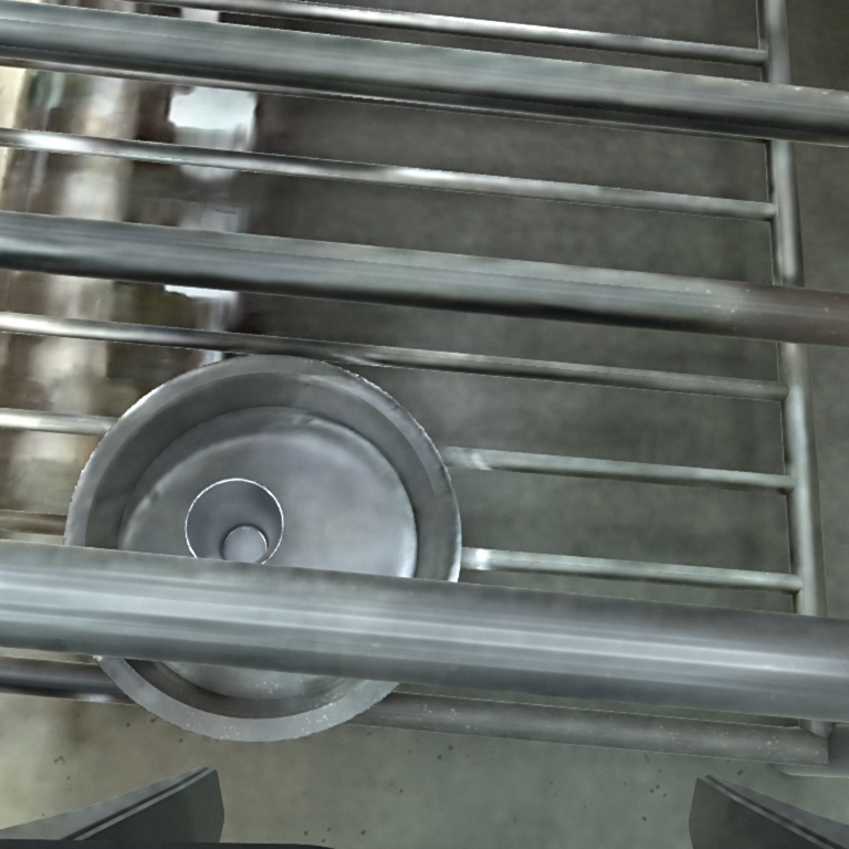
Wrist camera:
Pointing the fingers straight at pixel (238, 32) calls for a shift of 6.9 centimeters to the left and 7.3 centimeters up.
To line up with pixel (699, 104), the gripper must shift right.
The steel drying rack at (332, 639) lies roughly 9.3 centimeters from the fingertips.
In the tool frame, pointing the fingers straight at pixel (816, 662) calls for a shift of 9.0 centimeters to the right and 5.0 centimeters down.
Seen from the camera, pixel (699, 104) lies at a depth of 32.0 centimeters.
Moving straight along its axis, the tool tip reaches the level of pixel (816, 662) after 8.3 centimeters.
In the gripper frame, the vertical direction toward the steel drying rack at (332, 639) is down.
